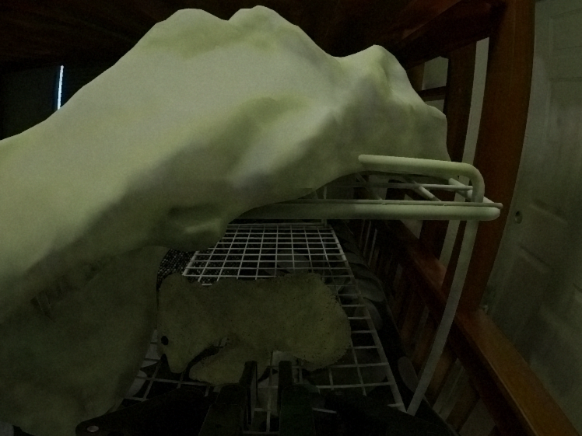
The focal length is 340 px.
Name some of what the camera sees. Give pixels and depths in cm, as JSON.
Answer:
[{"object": "plush toy", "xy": [282, 309], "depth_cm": 26.8}, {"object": "white wire shelf rack", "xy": [372, 327], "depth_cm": 34.8}, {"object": "white cloth", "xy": [84, 230], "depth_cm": 7.2}]

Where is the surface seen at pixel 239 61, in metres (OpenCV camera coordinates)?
(-0.019, -0.057, 0.113)

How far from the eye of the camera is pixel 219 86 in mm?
103

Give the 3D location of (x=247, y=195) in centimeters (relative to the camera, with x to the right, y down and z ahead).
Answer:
(-1.3, -0.7, 9.9)

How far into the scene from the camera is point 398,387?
16.77 inches

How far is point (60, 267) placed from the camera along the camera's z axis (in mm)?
73

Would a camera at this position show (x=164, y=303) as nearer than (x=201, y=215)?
No

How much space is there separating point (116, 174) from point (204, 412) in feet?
0.336

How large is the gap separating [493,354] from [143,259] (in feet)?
1.406

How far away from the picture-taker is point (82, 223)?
72 mm

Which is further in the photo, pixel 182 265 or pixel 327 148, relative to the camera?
pixel 182 265

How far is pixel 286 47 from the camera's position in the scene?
0.126 m

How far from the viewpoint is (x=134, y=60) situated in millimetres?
100

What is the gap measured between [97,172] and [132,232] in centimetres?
1.9

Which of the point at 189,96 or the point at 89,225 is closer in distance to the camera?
the point at 89,225

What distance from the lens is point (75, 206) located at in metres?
0.072

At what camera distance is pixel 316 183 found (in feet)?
0.355

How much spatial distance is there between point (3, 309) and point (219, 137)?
8.1 cm
